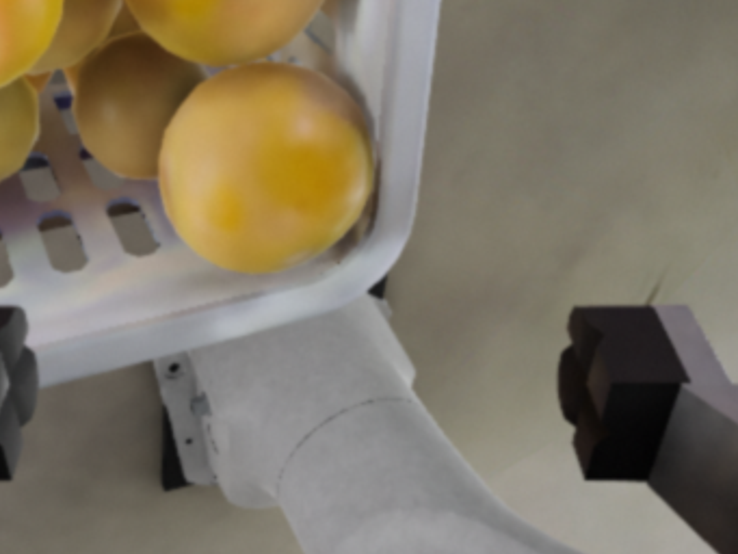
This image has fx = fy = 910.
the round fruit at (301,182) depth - 25.3 centimeters.
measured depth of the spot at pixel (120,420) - 66.6 centimeters.
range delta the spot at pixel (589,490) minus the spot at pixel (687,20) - 36.1 centimeters.
